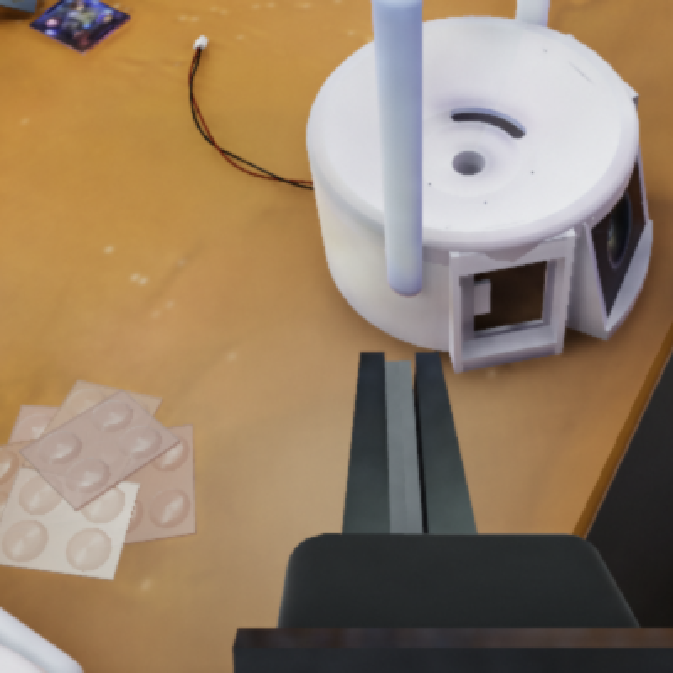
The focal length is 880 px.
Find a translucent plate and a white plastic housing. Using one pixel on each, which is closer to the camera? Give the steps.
Translucent plate: pixel (58, 456), depth ≈ 24.7 cm
White plastic housing: pixel (487, 120), depth ≈ 31.7 cm
Comparison: 24.7 < 31.7
Closer: translucent plate
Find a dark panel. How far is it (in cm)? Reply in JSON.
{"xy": [73, 29], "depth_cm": 37.7}
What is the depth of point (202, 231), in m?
0.310
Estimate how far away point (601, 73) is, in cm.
26.2
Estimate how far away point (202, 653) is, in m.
0.230
